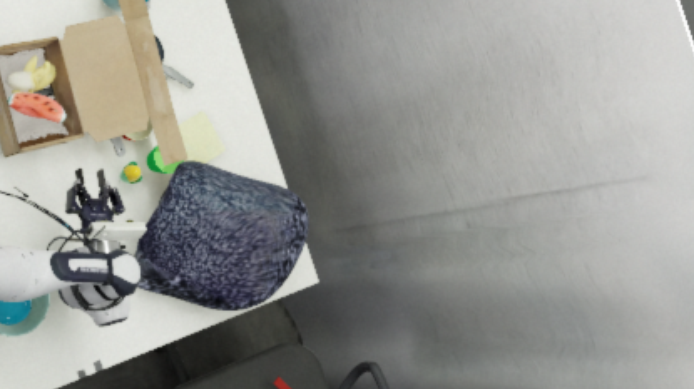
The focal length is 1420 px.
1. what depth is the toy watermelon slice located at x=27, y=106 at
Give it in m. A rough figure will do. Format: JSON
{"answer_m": 3.1}
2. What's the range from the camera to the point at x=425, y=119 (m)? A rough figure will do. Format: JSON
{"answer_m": 3.4}
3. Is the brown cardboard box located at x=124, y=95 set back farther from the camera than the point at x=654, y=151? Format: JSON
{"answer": true}
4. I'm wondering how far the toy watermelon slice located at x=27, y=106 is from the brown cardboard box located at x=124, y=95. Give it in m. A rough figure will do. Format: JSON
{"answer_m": 0.2}
